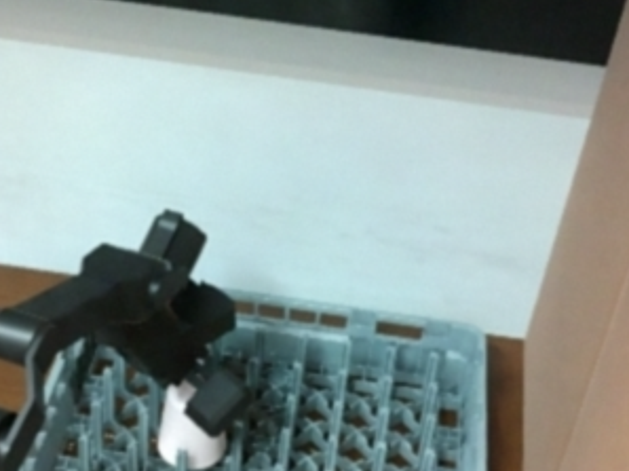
In camera coordinates, the grey dishwasher rack seen at (288, 341) has a depth of 1.47 m.
Going straight from the grey dishwasher rack seen at (288, 341) to the spot at (269, 273) covers 0.13 m.
Taking the spot at (163, 364) as the reference, the spot at (577, 87) is farther away by 0.25 m.
The Euclidean distance from the spot at (13, 157) to the spot at (577, 87) measures 0.71 m.
The camera sees the spot at (13, 157) at a depth of 1.50 m.
From where the picture was taken, the spot at (347, 224) is about 1.50 m away.
From the viewpoint of this photo, the spot at (286, 91) is 1.40 m away.
The range from the camera to the spot at (269, 273) is 1.56 m.
